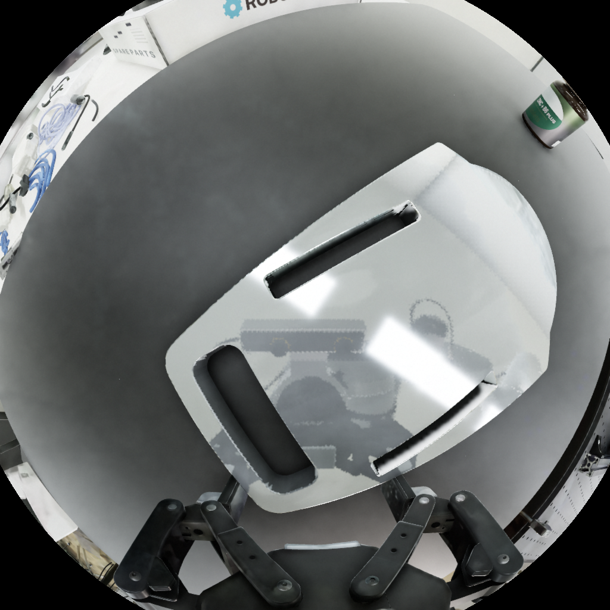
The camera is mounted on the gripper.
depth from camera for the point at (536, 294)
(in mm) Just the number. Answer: 110
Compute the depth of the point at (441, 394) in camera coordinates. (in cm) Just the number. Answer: 11
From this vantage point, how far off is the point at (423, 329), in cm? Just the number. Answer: 11
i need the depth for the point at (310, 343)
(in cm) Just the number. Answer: 11
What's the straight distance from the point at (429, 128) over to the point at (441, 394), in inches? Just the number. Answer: 8
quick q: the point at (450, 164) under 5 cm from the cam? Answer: no
